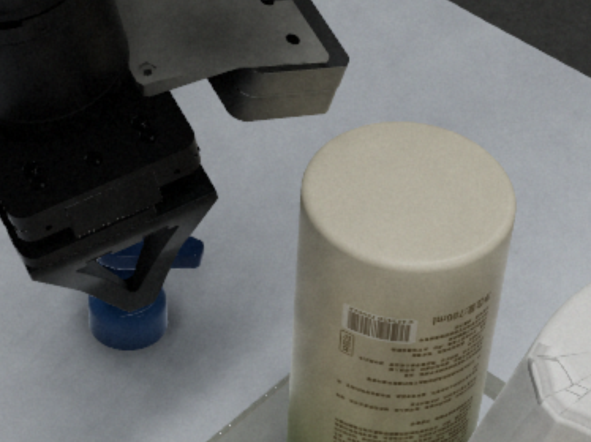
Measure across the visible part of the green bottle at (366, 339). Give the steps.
Actual span ≈ 7.6 cm
Edges: (292, 335), (491, 348)
Span in the image = sqrt((491 - 292)^2 + (348 - 335)^2) = 199 px
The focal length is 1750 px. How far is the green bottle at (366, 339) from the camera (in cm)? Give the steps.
Depth = focal length * actual span / span in the image = 1750 * 7.6 / 199 = 66.8 cm
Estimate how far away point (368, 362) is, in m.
0.644
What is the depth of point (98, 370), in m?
0.824
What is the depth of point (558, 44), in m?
1.973
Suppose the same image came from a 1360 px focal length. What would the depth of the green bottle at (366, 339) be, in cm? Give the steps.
Depth = focal length * actual span / span in the image = 1360 * 7.6 / 199 = 51.9 cm
